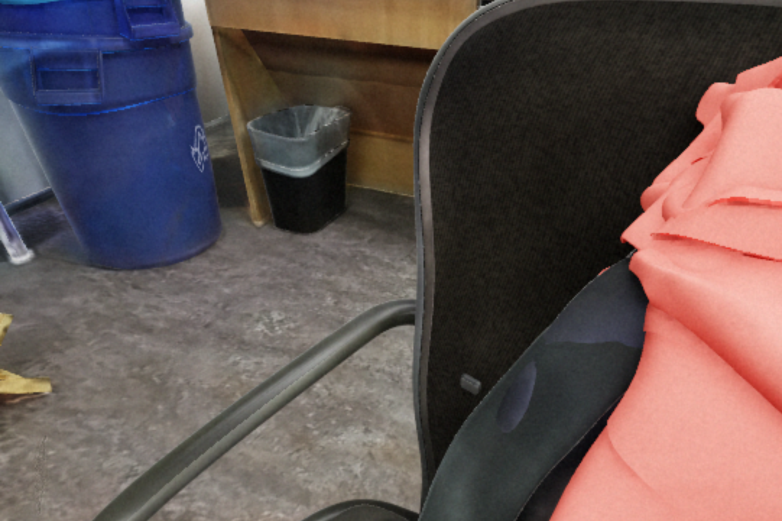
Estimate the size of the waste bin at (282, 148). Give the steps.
Actual size ~ 49.0 cm
Opposite edges: (294, 231), (300, 105)
Size in the image = sqrt((300 - 294)**2 + (231 - 105)**2) = 126 px
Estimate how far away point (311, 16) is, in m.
1.517
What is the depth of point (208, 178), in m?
1.828
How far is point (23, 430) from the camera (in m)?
1.205
